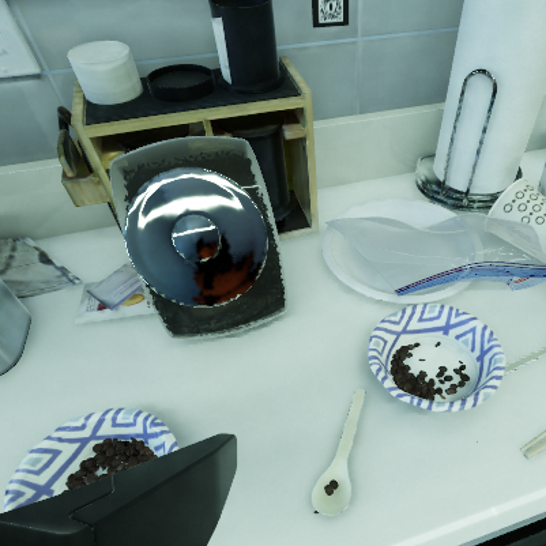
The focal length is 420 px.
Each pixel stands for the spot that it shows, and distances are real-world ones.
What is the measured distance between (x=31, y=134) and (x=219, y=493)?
2.227 ft

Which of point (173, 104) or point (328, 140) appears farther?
point (328, 140)

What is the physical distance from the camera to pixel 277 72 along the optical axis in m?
0.569

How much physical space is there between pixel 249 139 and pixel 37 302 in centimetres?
35.4

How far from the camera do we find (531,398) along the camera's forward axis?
1.344 feet

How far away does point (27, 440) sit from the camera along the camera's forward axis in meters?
0.468

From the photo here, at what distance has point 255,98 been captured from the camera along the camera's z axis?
549mm

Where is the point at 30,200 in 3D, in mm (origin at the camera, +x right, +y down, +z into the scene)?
(-326, -85, 699)

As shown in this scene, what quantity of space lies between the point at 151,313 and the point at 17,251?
249mm

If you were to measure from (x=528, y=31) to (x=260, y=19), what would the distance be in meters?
0.307

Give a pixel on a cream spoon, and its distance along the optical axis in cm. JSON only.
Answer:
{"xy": [332, 503], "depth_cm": 36.0}

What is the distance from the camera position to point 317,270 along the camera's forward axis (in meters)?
0.612

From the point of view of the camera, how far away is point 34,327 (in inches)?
23.39

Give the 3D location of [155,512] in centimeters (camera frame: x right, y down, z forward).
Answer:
(-1.9, 4.1, 6.9)

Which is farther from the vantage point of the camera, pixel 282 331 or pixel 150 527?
pixel 282 331

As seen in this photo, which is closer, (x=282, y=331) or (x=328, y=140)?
(x=282, y=331)

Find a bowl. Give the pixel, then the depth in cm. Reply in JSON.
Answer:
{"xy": [435, 323], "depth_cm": 48.4}

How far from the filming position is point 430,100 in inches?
28.53

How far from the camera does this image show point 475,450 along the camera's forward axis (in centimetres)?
37.7
